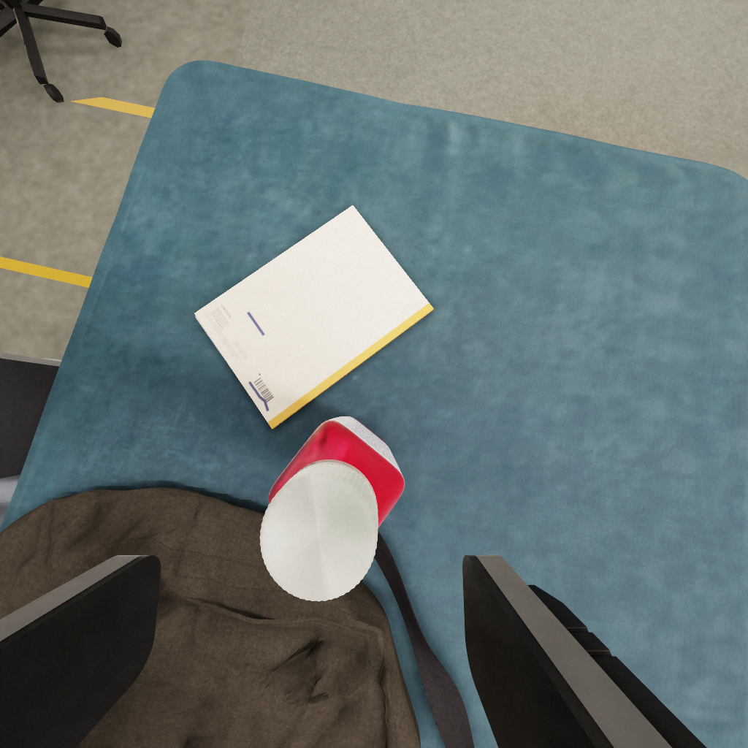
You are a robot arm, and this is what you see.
Q1. Looking down from my wrist, is point (387,258) off to my left? Answer in JSON.
A1. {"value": false}

Q2. Camera-to-point (295,443) range in cm? Roughly is fine. Answer in JSON.
A2. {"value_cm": 28}

Q3. By how much, and which way, is point (501,417) off to the side of the gripper in cm? Roughly is fine. Answer in JSON. Count right as positive.
A3. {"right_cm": 14}

Q4. what sideways move puts the gripper in line with point (295,443) in cm? Roughly is fine. Answer in JSON. Count right as positive.
A4. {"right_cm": -7}

Q5. How far ahead of the fingertips is the white booklet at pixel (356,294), measured along the gripper's pointing direction in cm? Roughly is fine. Answer in JSON.
A5. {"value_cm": 22}

Q6. How much further along its pointing direction must the tool tip go to reach the level of point (501,417) in cm? Roughly is fine. Answer in JSON.
A6. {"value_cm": 22}

Q7. would 40 cm of forward travel leave the gripper short of point (387,258)
Answer in JSON.
A7. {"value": false}

